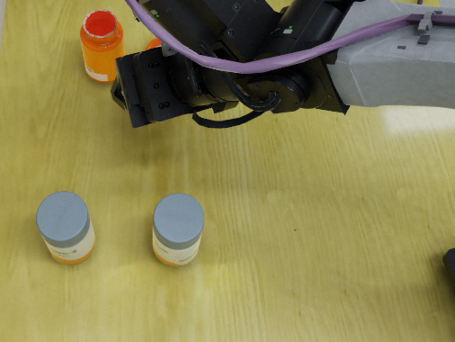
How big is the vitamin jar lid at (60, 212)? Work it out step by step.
Real size ≈ 5.2 cm
Endpoints: (54, 192), (71, 243)
Size in pixels = sqrt((71 - 54)^2 + (243 - 192)^2) = 54 px
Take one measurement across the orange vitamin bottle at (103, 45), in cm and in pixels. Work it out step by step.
Real size ≈ 5.0 cm
Endpoints: (81, 47), (124, 44)
Size in pixels = sqrt((124 - 81)^2 + (47 - 44)^2) = 43 px
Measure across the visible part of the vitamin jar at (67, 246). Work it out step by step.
Real size ≈ 4.9 cm
Endpoints: (51, 254), (94, 235)
Size in pixels = sqrt((94 - 51)^2 + (254 - 235)^2) = 47 px
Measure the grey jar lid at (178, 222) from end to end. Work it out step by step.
Real size ≈ 5.2 cm
Endpoints: (178, 192), (178, 247)
Size in pixels = 247 - 192 = 55 px
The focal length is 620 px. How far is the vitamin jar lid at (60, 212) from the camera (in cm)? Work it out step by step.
Distance from the camera = focal length * real size / size in pixels = 620 * 5.2 / 54 = 59.7 cm
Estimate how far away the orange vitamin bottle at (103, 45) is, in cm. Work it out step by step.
Distance from the camera = focal length * real size / size in pixels = 620 * 5.0 / 43 = 72.1 cm
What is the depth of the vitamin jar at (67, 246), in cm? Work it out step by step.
Distance from the camera = focal length * real size / size in pixels = 620 * 4.9 / 47 = 64.6 cm
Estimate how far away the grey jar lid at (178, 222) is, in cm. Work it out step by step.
Distance from the camera = focal length * real size / size in pixels = 620 * 5.2 / 55 = 58.6 cm
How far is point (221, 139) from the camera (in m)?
0.750
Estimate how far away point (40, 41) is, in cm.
81.7
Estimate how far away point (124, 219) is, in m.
0.698
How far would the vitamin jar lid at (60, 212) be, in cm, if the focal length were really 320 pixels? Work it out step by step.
Distance from the camera = focal length * real size / size in pixels = 320 * 5.2 / 54 = 30.8 cm
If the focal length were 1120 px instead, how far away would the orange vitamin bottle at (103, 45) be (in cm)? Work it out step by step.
Distance from the camera = focal length * real size / size in pixels = 1120 * 5.0 / 43 = 130.2 cm
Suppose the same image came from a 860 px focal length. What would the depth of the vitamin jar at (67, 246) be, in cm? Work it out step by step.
Distance from the camera = focal length * real size / size in pixels = 860 * 4.9 / 47 = 89.7 cm
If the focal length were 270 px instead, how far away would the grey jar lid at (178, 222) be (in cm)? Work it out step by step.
Distance from the camera = focal length * real size / size in pixels = 270 * 5.2 / 55 = 25.5 cm
